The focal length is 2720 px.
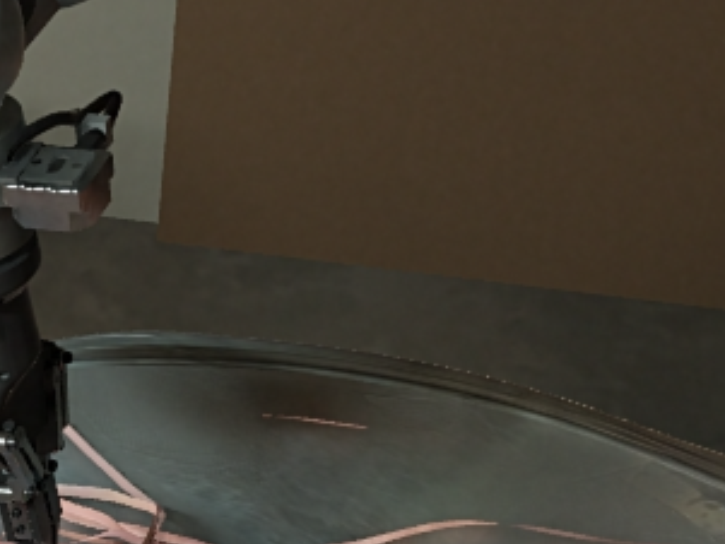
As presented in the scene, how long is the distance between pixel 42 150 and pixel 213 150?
1.891 m

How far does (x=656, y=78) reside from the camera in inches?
121.44

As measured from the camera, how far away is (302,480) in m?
1.584

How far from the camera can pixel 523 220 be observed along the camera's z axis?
3.196m

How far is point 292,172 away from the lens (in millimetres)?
3174

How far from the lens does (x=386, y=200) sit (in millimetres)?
3190

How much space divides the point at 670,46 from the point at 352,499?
157.5 cm

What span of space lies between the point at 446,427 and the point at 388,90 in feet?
4.907

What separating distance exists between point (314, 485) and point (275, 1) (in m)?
1.533

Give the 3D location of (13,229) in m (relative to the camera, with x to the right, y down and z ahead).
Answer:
(-0.165, -0.020, 1.283)

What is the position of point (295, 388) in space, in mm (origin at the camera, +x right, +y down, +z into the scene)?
(-41, 71, 1659)

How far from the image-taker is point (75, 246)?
3.206 metres

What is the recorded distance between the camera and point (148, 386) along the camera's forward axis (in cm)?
164.4

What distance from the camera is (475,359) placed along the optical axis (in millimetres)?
3106

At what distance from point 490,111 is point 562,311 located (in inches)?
10.34

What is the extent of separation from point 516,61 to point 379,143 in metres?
0.190

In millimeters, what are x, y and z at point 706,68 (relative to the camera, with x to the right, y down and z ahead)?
(386, -228, 3075)

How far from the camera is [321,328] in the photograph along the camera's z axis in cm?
312.3
